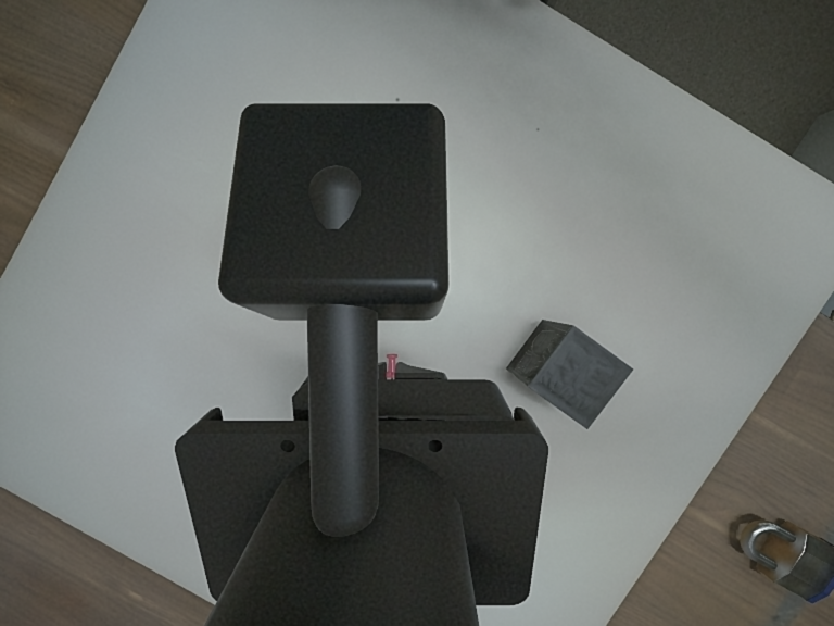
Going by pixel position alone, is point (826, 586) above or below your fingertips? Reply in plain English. In the frame, point (826, 586) is below the fingertips.
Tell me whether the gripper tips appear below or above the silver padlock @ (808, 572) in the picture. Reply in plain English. The gripper tips appear above the silver padlock @ (808, 572) in the picture.
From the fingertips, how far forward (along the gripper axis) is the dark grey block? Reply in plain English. Around 24 mm to go.
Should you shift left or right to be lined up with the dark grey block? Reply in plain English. Going by the photo, right.
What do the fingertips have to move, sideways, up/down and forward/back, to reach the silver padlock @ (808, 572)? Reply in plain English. To get to the silver padlock: 355 mm to the right, 203 mm down and 24 mm forward.
